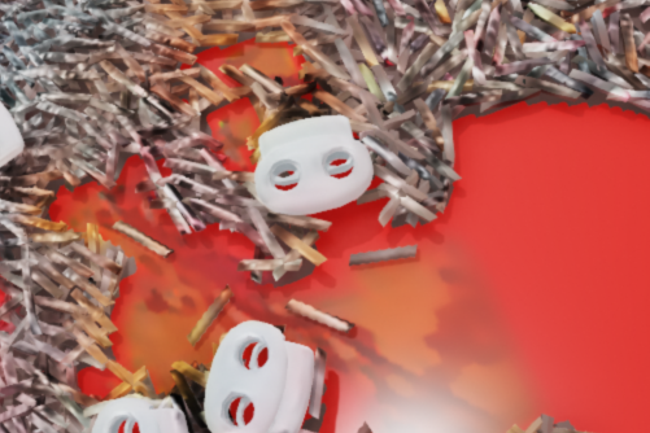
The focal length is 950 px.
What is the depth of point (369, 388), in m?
0.171
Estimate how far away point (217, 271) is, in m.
0.182
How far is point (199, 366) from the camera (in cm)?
17.4
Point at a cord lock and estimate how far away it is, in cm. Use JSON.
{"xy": [278, 420], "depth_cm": 16.4}
